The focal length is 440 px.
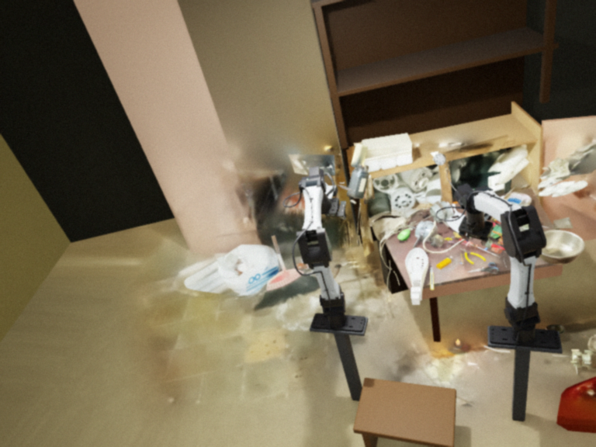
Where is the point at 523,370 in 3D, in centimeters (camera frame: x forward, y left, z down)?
(148.6, -75.5, 49.3)

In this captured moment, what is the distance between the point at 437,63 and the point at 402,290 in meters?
1.124

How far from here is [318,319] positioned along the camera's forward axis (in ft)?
5.556

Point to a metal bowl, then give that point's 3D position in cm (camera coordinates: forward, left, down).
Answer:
[553,251], at (171.4, -98.8, 10.9)

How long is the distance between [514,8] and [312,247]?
4.905 ft

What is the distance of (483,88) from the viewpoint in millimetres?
2179

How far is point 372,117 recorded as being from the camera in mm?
2279

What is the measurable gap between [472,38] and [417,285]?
1201 mm

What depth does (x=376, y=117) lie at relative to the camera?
227.9 cm

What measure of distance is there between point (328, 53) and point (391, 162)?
578mm

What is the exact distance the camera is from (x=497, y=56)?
1.787 meters

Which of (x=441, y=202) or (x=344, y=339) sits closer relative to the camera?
(x=344, y=339)

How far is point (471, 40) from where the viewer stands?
2037mm

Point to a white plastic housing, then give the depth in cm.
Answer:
[414,271], 178.1 cm

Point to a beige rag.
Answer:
(393, 223)

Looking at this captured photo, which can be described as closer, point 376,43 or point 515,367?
point 515,367

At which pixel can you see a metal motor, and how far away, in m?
[421, 229], 1.896 m

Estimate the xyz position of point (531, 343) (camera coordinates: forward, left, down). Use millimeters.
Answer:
(1395, -736, 377)

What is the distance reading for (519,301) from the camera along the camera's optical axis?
1.328 metres

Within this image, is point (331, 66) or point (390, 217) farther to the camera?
point (390, 217)

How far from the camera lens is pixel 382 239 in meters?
2.023
